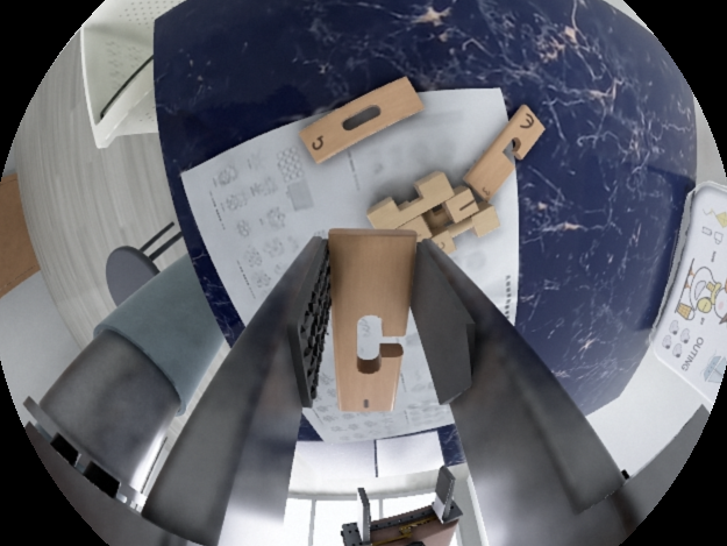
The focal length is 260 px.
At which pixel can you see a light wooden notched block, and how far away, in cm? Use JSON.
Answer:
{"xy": [498, 164], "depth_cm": 17.4}

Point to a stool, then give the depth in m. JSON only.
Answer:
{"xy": [121, 261], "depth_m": 0.532}

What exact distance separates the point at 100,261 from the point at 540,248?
1997 millimetres

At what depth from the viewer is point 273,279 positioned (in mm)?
226

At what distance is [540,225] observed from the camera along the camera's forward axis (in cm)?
20.7

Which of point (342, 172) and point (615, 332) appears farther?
point (615, 332)

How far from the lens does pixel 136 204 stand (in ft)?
2.938

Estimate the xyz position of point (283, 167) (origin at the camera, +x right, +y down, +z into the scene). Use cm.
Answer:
(-6.3, -8.3, 18.4)

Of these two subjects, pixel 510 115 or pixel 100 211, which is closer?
pixel 510 115

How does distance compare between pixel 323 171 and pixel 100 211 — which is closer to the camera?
pixel 323 171

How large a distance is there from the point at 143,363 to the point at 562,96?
0.522 m

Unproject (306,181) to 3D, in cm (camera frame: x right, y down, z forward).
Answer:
(-4.5, -7.2, 19.0)

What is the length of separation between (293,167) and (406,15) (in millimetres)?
160

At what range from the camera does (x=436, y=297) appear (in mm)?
61

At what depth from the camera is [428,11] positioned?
0.127 m

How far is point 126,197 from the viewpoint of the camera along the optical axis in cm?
87.4

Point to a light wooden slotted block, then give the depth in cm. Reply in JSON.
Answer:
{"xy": [323, 136], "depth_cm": 16.7}

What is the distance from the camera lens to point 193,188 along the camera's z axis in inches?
7.34

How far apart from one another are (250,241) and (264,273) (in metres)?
0.032

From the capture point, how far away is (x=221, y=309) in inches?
9.59
